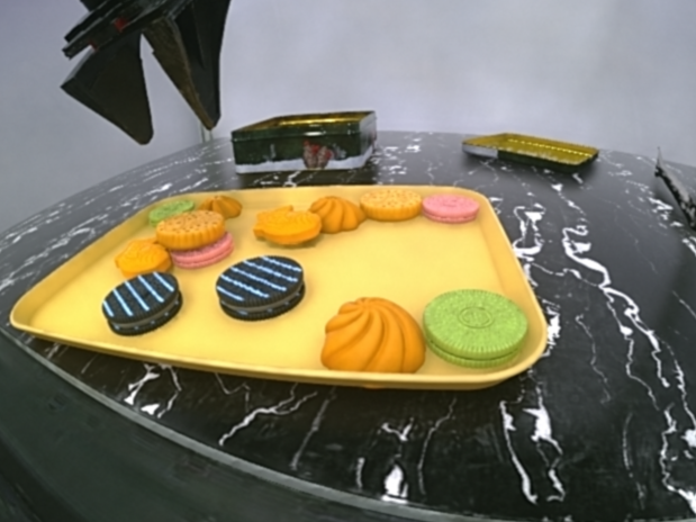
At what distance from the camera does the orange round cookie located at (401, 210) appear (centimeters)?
27.0 cm
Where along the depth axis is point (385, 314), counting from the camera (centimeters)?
14.4 cm
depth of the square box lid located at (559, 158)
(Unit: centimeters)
48.8 cm
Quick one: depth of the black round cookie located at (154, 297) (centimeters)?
17.8 cm
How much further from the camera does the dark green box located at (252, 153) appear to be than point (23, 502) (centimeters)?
37.5 cm
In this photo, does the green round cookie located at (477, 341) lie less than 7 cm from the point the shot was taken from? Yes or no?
no
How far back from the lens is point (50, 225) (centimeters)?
38.6 cm
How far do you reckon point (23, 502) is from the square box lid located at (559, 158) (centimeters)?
64.1 cm
